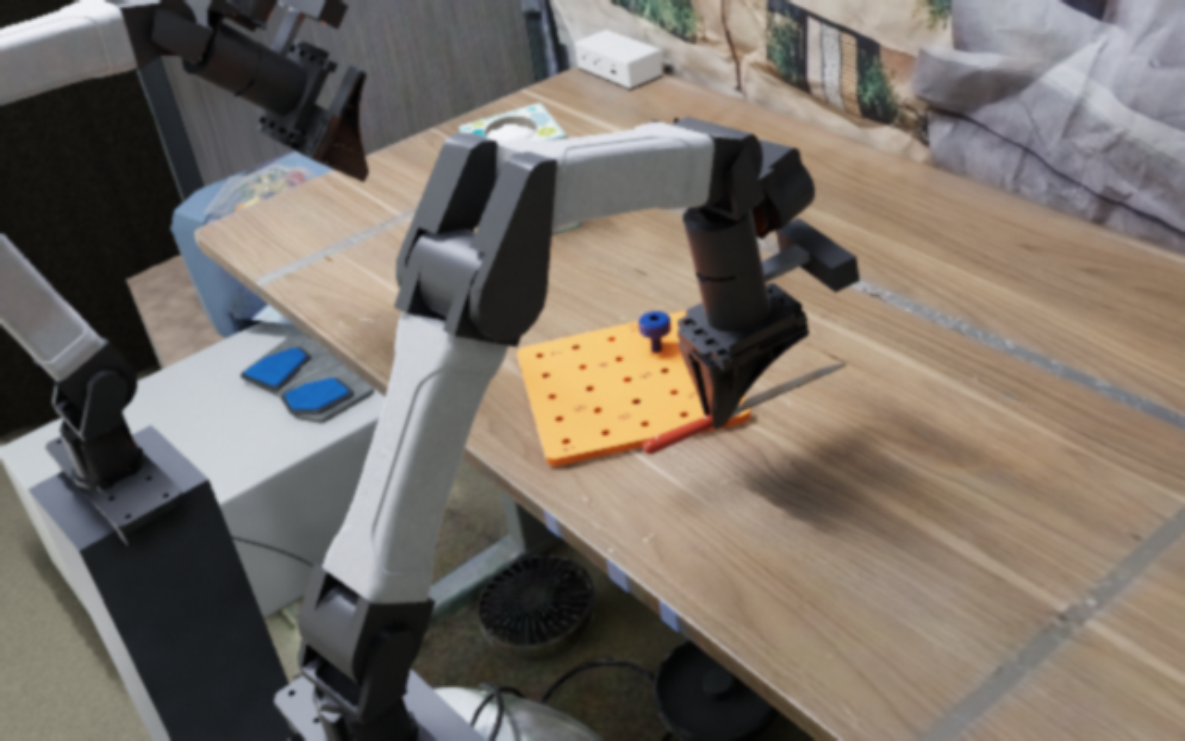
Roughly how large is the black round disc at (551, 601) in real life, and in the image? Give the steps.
True size ≈ 20.3 cm
Edge pixels: (485, 635), (592, 581)
Size in the image = sqrt((592 - 485)^2 + (635 - 581)^2) = 120 px
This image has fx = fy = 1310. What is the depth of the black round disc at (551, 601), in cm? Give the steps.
Distance from the camera = focal length * true size / size in the image = 1310 * 20.3 / 120 = 221.6 cm
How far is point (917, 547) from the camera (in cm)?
110.9
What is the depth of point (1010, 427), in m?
1.221
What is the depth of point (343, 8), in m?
1.260
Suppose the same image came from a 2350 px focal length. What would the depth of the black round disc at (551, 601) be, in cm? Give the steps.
Distance from the camera = focal length * true size / size in the image = 2350 * 20.3 / 120 = 397.5 cm
